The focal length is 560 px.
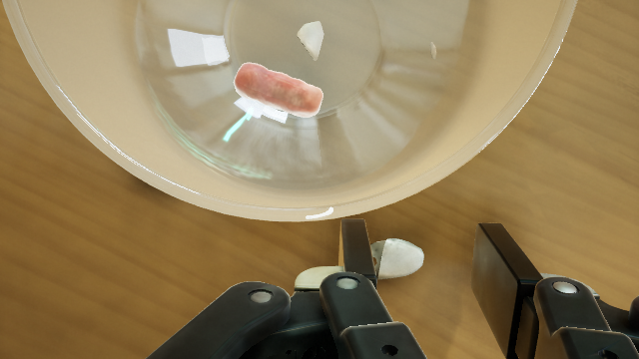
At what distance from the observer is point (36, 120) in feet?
0.578

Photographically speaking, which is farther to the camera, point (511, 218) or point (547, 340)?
point (511, 218)

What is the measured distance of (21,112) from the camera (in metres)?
0.176

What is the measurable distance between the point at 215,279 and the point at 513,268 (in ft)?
0.310

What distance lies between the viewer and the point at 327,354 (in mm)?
118

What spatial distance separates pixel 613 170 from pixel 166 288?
5.84 inches

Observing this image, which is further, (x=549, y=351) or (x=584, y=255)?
(x=584, y=255)

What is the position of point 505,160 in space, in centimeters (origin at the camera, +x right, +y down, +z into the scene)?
(5.9, -0.6, 17.8)

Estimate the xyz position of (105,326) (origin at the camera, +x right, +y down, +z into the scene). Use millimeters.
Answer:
(-70, 48, 185)

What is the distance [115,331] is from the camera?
0.608ft

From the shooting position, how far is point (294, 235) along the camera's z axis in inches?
7.14

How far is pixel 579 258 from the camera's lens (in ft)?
0.600

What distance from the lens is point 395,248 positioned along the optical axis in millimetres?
176

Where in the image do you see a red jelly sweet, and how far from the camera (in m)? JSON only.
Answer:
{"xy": [260, 84], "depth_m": 0.154}

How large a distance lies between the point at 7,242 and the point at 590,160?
0.617 feet

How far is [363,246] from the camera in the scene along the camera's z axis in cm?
14.4

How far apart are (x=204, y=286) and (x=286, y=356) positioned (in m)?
0.075

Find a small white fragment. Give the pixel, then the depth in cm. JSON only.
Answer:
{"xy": [404, 254], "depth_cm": 17.7}
